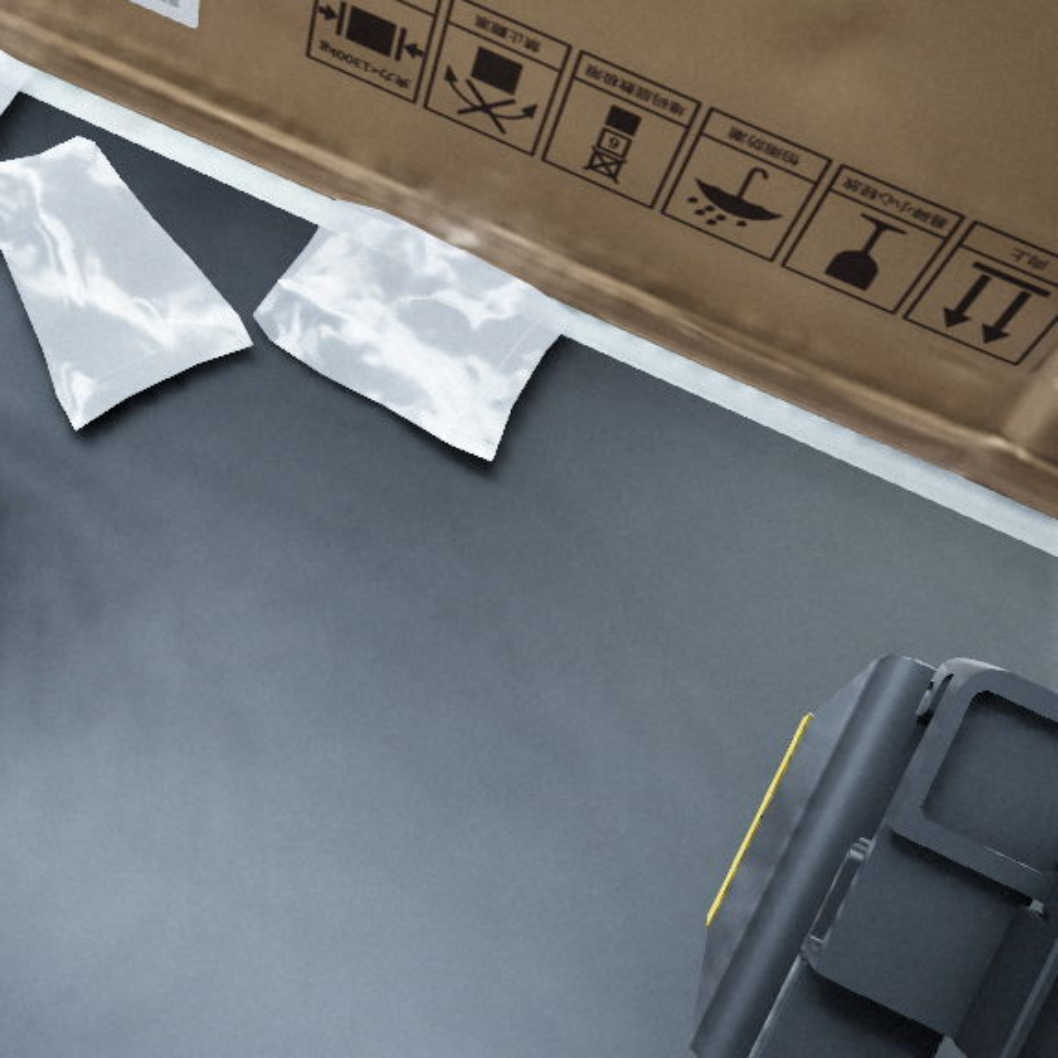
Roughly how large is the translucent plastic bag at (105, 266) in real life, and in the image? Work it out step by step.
Physical span ~ 8.9 cm
Opposite edges: (49, 150), (160, 381)
Apparent span = sqrt((160 - 49)**2 + (381 - 150)**2) = 256 px
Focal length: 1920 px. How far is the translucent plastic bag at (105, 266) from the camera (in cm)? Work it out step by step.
Distance = focal length * physical span / apparent span = 1920 * 8.9 / 256 = 66.8 cm
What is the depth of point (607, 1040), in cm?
58.7
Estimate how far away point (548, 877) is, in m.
0.605
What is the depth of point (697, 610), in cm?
64.8
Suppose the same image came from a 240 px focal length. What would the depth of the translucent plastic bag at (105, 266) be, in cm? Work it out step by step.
Distance = focal length * physical span / apparent span = 240 * 8.9 / 256 = 8.3 cm
